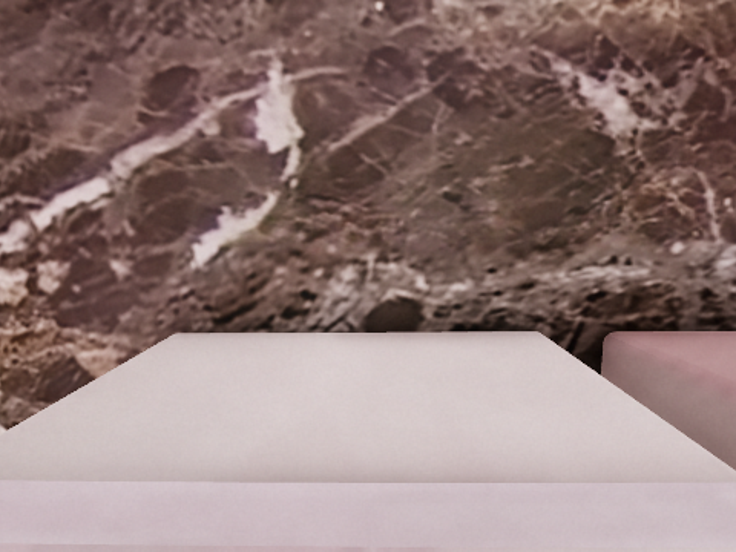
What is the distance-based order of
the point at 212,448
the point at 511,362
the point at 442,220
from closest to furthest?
the point at 212,448 < the point at 511,362 < the point at 442,220

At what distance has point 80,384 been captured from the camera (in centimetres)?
10.5

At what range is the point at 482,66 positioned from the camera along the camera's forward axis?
0.309 ft

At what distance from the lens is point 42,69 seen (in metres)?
0.094

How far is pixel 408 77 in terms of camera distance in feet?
0.310

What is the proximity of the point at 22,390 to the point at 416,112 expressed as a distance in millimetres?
137

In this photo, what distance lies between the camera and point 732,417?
67 mm

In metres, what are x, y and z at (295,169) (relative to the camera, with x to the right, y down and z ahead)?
(-0.019, -0.028, 0.098)

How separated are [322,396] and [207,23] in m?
0.096

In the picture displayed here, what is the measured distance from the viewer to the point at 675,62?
0.094 metres

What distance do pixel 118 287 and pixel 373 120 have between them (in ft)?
0.275

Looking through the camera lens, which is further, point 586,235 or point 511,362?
point 586,235

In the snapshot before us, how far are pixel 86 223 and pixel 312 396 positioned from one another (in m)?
0.084

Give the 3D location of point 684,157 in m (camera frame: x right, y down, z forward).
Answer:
(0.081, -0.031, 0.097)

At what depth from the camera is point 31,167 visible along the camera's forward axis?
9.7 centimetres

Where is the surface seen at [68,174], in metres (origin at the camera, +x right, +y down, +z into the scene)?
(-0.081, -0.028, 0.098)

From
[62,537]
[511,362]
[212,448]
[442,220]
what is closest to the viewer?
[62,537]

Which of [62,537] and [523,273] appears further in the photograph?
[523,273]

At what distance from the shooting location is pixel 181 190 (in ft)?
0.322

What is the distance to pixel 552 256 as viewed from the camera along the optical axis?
0.100 metres

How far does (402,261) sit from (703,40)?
3.61 inches

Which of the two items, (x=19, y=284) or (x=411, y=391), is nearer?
(x=411, y=391)

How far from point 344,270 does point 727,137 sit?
104mm
